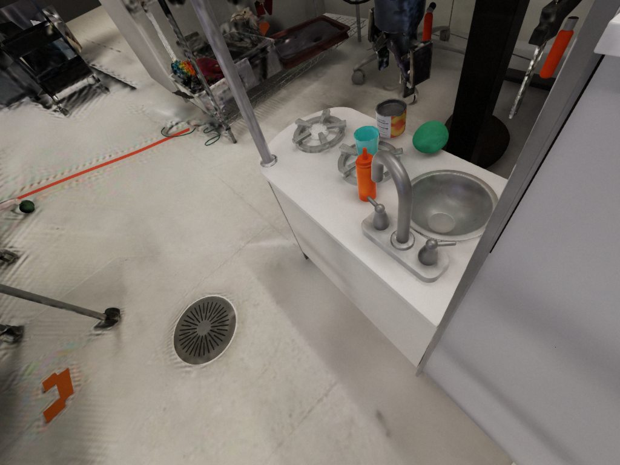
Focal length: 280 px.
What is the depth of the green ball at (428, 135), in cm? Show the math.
Real size ≈ 6.3 cm
Opposite edges: (419, 126), (441, 148)
Apparent size = √((441 − 419)² + (148 − 126)²) = 31 px
Depth = focal length × real size ÷ apparent size = 280 × 6.3 ÷ 31 = 56.9 cm
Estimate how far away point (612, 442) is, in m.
0.263
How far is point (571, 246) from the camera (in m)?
0.170
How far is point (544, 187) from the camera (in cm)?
16.0
